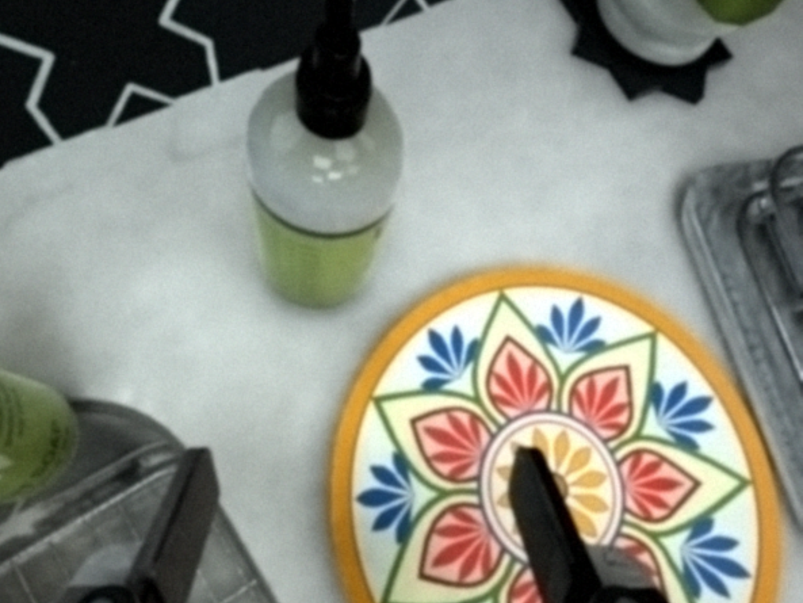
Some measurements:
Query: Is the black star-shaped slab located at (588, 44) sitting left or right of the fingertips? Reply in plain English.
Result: The black star-shaped slab located at (588, 44) lies to the gripper's right.
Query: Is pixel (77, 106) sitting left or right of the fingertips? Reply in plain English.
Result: From the hand's current position, pixel (77, 106) is to the left.
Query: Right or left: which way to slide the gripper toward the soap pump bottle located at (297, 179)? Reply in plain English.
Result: To line up with the soap pump bottle located at (297, 179), the gripper must shift left.
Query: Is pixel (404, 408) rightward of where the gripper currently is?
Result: yes
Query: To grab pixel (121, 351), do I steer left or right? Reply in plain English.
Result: To bring the tool in line with pixel (121, 351), nudge it left.
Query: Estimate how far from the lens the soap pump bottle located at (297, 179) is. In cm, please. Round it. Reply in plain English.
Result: The camera is separated from the soap pump bottle located at (297, 179) by 17 cm.
